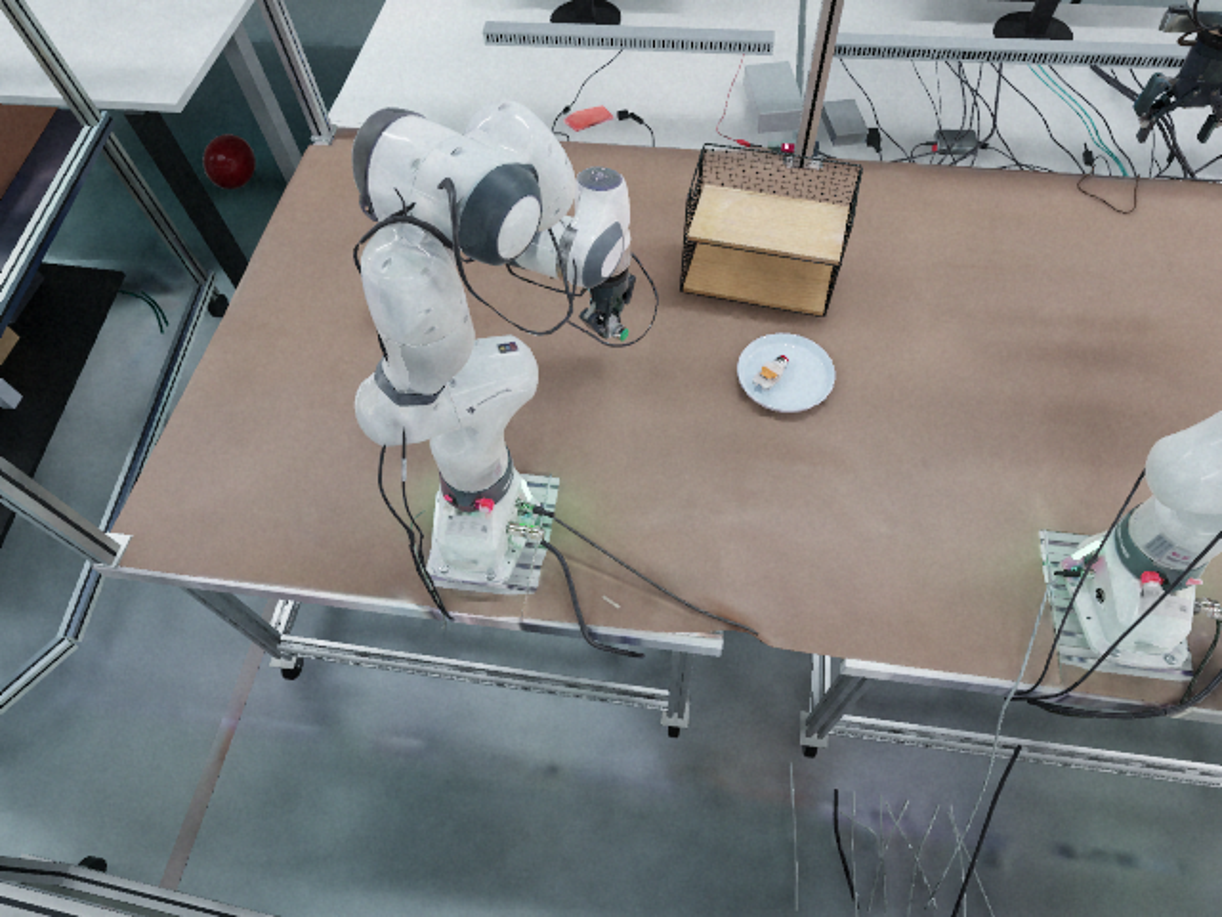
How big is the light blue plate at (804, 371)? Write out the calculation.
True size ≈ 18.6 cm
Edge pixels: (737, 373), (834, 373)
Size in pixels = 834 - 737 = 97 px
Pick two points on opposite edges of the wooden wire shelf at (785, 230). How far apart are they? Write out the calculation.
True size ≈ 31.4 cm
Edge pixels: (685, 213), (847, 242)
Size in pixels = √((847 - 685)² + (242 - 213)²) = 165 px
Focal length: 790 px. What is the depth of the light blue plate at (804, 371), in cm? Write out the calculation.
Depth = focal length × true size / size in pixels = 790 × 18.6 / 97 = 151.5 cm
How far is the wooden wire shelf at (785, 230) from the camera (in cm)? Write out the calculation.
Depth = focal length × true size / size in pixels = 790 × 31.4 / 165 = 150.3 cm
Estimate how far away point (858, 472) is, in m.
1.415
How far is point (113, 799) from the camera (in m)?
1.886
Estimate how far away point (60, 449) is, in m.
2.418
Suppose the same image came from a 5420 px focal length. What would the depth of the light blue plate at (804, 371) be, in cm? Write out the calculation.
Depth = focal length × true size / size in pixels = 5420 × 18.6 / 97 = 1039.3 cm
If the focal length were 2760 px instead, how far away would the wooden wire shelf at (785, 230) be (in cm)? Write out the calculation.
Depth = focal length × true size / size in pixels = 2760 × 31.4 / 165 = 525.2 cm
